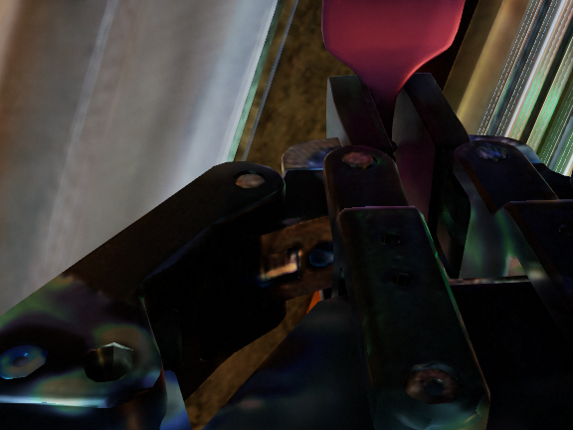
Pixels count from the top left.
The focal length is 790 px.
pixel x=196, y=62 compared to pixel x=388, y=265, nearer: Pixel x=388, y=265.
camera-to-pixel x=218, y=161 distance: 50.3 centimeters.
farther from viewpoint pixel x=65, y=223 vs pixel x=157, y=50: Pixel x=65, y=223.
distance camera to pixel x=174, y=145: 53.0 centimeters.
